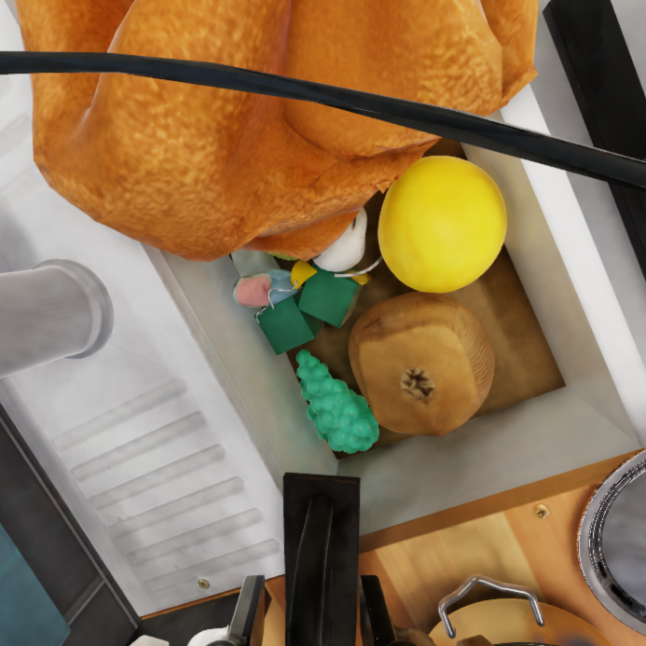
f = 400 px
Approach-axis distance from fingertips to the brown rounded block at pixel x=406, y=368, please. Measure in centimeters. 4.2
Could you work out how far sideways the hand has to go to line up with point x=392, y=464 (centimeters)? right by 5.0
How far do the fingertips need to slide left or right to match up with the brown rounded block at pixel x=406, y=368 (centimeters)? right by 4.7
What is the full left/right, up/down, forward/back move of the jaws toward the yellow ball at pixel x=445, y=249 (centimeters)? right by 5.9, up by 13.9, forward by 1.6
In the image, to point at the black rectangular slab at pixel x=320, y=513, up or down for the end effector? up
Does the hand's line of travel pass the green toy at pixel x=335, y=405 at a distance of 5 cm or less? No
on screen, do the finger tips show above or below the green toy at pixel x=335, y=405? Below
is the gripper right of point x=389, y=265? No
